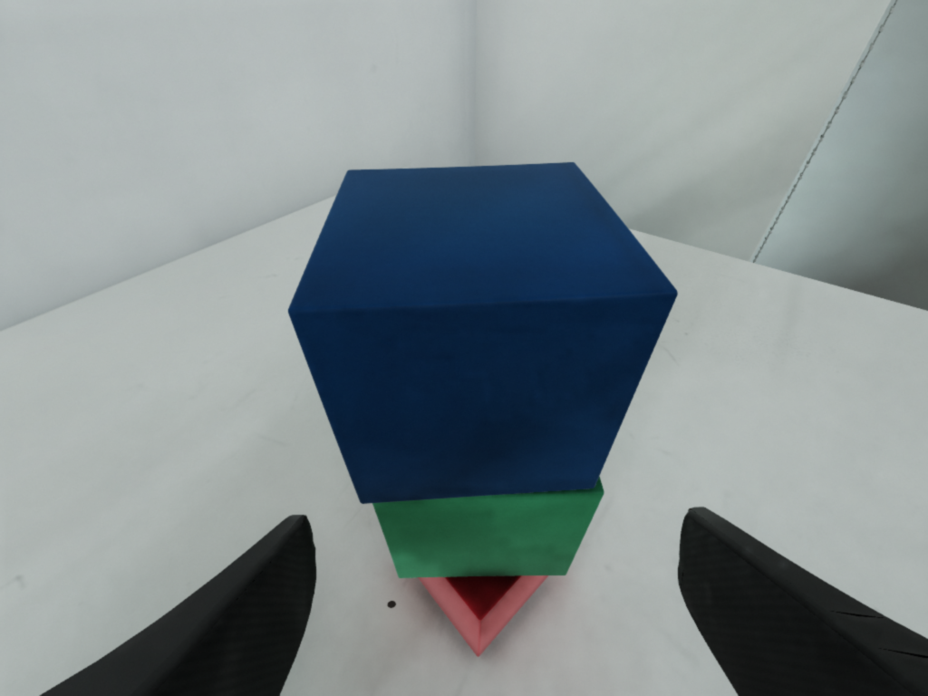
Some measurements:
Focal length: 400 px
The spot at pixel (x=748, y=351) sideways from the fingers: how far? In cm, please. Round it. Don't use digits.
Right: eighteen centimetres
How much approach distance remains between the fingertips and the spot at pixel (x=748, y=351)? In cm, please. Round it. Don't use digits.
Seventeen centimetres
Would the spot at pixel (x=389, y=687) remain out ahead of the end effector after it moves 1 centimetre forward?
Yep
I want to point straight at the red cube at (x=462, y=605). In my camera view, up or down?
Down
